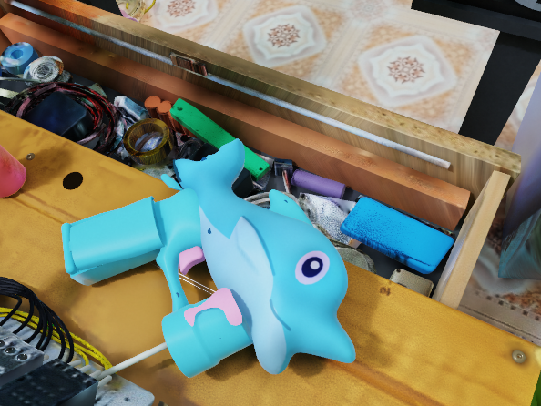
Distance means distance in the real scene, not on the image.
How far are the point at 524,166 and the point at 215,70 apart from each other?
75.6cm

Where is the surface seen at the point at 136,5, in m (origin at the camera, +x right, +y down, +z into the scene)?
(-0.465, -0.684, 1.625)

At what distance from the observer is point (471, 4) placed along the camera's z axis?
0.416 meters

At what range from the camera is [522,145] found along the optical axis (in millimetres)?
1030

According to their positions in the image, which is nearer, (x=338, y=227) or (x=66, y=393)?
(x=66, y=393)

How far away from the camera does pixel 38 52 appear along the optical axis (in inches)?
25.60

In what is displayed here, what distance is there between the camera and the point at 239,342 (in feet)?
0.895

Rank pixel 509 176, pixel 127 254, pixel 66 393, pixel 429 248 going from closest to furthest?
pixel 66 393 < pixel 127 254 < pixel 509 176 < pixel 429 248

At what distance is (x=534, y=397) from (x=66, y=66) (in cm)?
102.0

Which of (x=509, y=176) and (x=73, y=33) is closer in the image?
(x=509, y=176)

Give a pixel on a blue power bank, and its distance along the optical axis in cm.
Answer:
(385, 233), 45.0 cm

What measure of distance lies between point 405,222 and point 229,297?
0.246 m

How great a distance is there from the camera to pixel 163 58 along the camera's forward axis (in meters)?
0.528

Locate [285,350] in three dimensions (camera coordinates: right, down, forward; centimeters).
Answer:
(0.9, 8.6, 26.3)

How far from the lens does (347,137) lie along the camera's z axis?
1.545 ft

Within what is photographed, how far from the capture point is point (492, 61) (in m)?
0.467

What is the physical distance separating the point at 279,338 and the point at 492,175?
9.89 inches

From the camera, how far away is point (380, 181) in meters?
0.466

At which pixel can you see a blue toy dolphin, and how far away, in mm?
(280, 274), 270 mm
